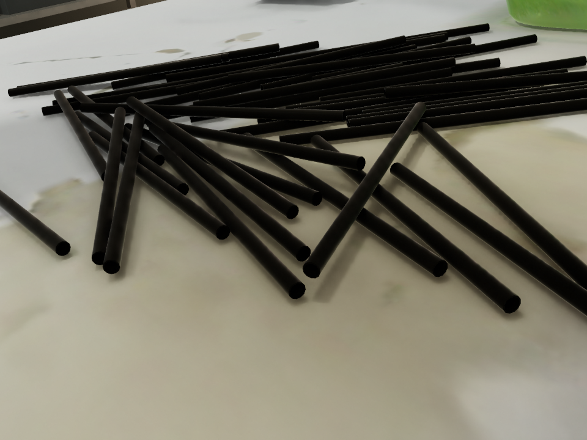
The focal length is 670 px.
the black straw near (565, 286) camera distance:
13.8 cm
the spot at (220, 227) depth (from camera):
17.9 cm
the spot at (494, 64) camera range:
29.8 cm
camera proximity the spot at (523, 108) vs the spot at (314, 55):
The spot at (523, 108)
